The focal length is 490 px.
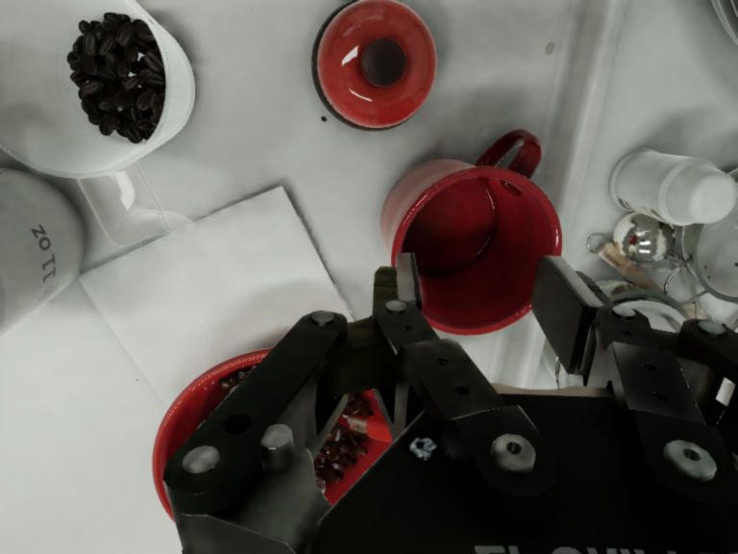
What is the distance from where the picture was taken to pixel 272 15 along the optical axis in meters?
0.275

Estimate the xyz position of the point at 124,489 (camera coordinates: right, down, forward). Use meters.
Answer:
(-0.182, 0.158, 0.367)

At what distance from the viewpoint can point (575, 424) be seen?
0.091 m

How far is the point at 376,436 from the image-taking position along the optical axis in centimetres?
30.5

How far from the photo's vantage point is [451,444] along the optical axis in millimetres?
81

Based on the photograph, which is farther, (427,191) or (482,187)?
(482,187)

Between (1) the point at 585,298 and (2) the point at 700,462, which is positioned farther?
(1) the point at 585,298

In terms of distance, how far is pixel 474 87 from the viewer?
30.1 cm

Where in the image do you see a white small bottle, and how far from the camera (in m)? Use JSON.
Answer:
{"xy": [660, 196], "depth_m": 0.290}

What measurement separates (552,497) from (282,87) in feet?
0.889

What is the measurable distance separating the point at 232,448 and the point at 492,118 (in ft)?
0.913

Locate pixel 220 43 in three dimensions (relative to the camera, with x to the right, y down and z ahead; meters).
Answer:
(-0.083, -0.131, 0.276)

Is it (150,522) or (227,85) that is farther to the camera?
(150,522)

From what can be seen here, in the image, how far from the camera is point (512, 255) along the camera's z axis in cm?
29.9

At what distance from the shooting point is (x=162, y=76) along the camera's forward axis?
0.266 meters

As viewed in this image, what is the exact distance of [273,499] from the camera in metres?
0.081

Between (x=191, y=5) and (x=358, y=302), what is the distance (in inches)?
7.92

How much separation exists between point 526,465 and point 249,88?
0.271 metres
